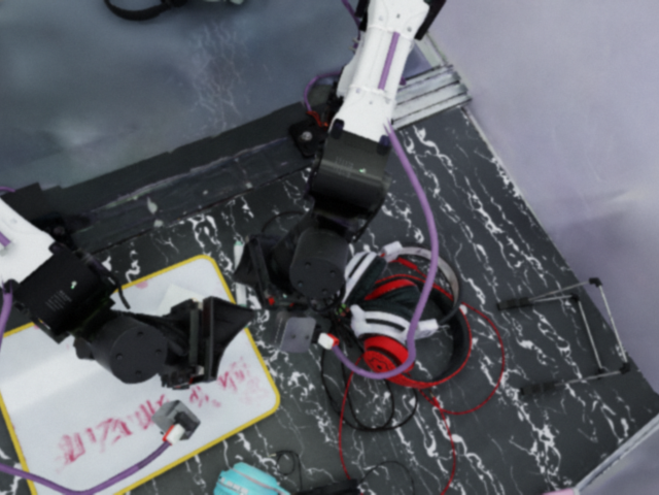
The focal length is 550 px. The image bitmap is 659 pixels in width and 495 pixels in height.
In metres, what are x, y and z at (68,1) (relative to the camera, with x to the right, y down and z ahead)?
(-0.479, -0.451, 1.019)

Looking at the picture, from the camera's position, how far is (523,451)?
2.955 ft

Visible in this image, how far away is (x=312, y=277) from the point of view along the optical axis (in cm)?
56.6

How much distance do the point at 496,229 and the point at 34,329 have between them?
0.800 m

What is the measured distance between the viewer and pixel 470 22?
1082 mm

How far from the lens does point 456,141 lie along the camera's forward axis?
1.096 meters

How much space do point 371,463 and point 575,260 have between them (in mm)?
586

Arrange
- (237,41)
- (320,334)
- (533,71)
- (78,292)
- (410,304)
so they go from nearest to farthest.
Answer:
(78,292)
(320,334)
(410,304)
(533,71)
(237,41)

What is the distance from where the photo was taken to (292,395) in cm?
85.5

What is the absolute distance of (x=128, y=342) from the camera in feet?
1.743

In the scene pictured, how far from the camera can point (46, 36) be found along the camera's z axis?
38.74 inches

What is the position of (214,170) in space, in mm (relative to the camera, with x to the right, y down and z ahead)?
(-201, -134, 965)

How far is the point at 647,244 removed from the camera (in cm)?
94.1

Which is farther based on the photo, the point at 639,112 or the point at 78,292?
the point at 639,112

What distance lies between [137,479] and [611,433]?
778 mm

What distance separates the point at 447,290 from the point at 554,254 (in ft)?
0.805

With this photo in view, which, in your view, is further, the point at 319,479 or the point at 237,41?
the point at 237,41
